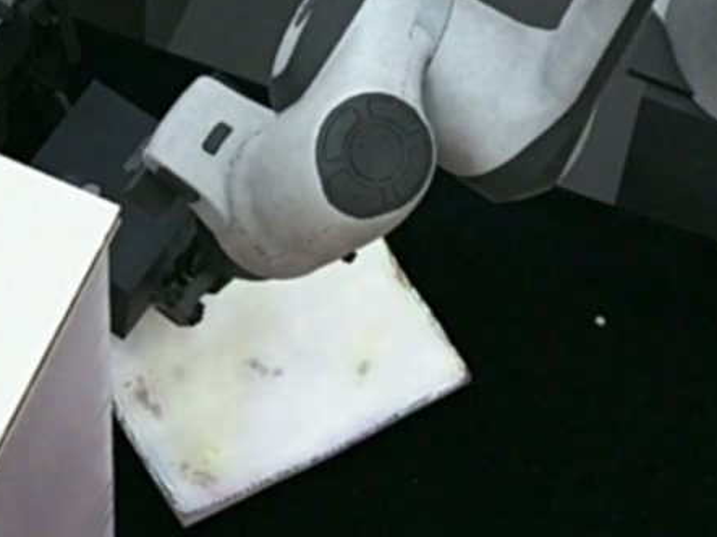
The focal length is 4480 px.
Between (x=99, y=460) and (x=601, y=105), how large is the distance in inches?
42.45

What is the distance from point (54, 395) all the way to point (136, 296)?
0.419 metres

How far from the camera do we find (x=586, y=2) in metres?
2.510

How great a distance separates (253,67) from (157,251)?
833 mm

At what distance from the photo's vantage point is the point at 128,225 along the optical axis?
9.129 ft

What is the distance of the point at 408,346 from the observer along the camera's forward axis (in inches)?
114.02

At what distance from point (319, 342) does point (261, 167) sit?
35.1cm

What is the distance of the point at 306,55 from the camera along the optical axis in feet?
8.396

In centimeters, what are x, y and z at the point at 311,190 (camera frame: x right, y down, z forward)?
(-2.6, -4.4, 251.3)

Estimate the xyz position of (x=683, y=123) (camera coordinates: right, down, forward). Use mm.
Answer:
(218, -97, 2998)

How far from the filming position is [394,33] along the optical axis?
8.370 feet

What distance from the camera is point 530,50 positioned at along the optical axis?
258.9cm

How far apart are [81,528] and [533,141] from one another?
354 mm

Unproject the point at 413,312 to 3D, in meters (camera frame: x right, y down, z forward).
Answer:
(0.036, 0.029, 2.907)

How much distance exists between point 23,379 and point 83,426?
9.61 inches

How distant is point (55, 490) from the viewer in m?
2.505

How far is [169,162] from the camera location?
2.627 metres

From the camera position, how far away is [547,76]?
256.4 cm
